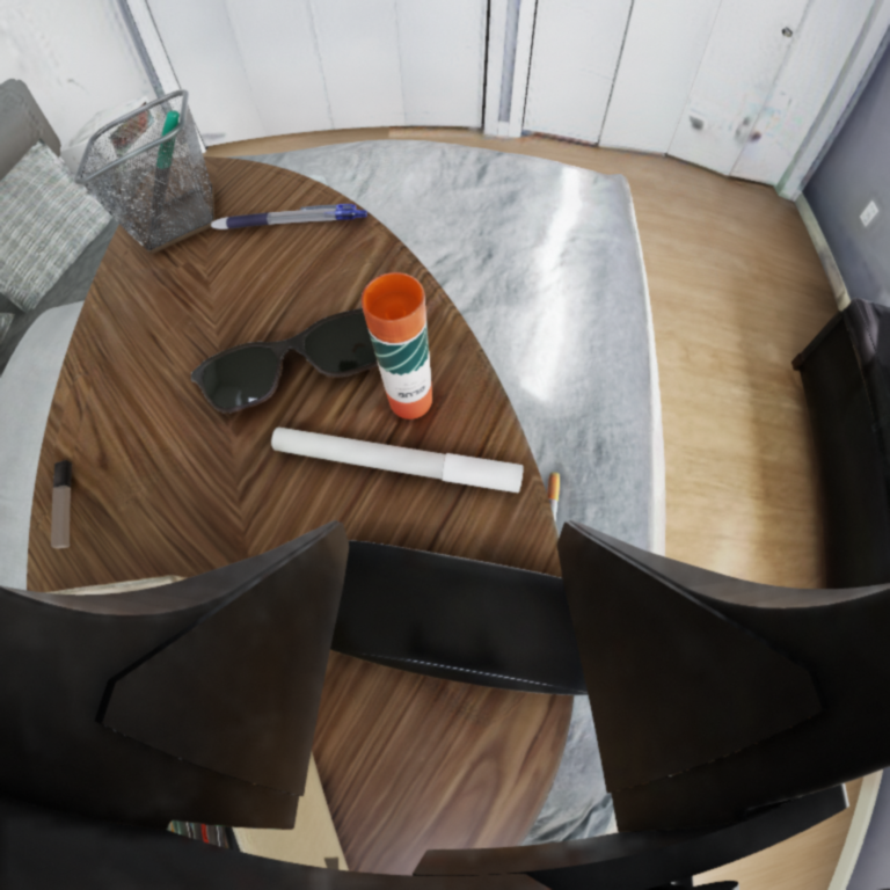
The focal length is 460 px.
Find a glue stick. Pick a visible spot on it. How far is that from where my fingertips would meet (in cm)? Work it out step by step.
Where the fingertips would meet: at (453, 533), depth ≈ 12.1 cm
Glue stick: at (392, 336), depth ≈ 18.6 cm
Ahead = object depth − fingertip depth = 18.6 − 12.1 = 6.5 cm
Right of the fingertips ≈ -2.4 cm
Down from the fingertips ≈ -6.9 cm
Distance = √(ahead² + right² + down²) = √(6.5² + (-2.4)² + (-6.9)²) = 9.8 cm
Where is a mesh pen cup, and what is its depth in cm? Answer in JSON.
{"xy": [185, 129], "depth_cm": 24.9}
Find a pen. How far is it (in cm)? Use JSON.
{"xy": [234, 221], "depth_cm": 32.4}
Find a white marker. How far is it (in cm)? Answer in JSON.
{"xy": [428, 464], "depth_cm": 25.0}
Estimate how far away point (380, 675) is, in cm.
22.6
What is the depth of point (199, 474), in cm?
26.3
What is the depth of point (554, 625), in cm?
20.8
